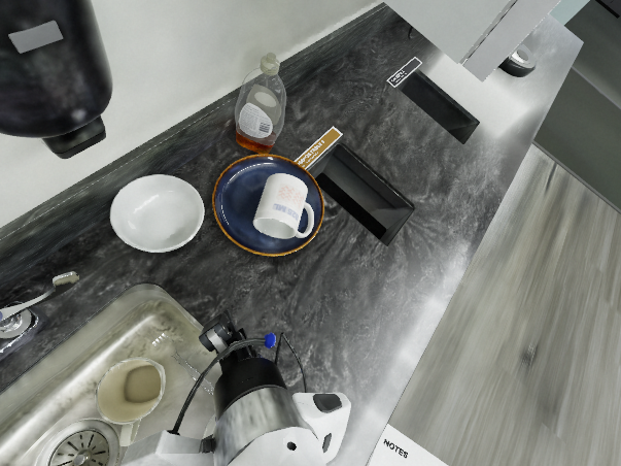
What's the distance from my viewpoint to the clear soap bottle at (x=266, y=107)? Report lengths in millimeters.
561

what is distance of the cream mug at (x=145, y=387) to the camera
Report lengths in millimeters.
596

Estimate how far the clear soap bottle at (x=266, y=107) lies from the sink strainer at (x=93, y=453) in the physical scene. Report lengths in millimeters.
676

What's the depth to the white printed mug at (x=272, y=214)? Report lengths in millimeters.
539

